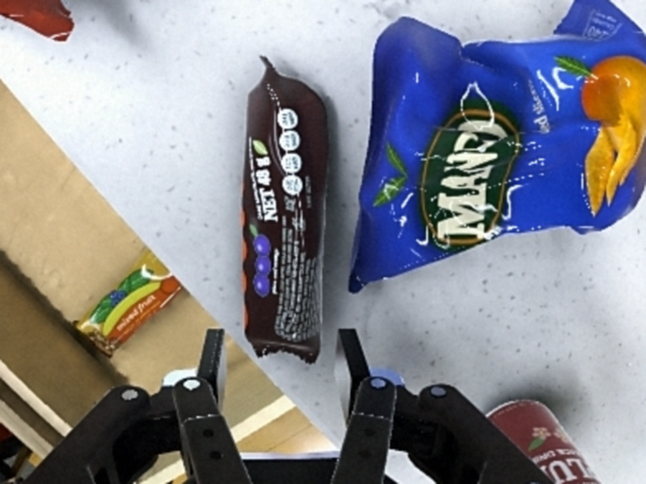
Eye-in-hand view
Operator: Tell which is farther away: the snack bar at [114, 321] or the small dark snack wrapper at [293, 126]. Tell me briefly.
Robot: The snack bar, by depth.
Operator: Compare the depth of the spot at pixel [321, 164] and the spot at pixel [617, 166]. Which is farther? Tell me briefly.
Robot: the spot at pixel [321, 164]
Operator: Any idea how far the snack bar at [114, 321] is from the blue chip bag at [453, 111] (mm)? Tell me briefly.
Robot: Roughly 303 mm.
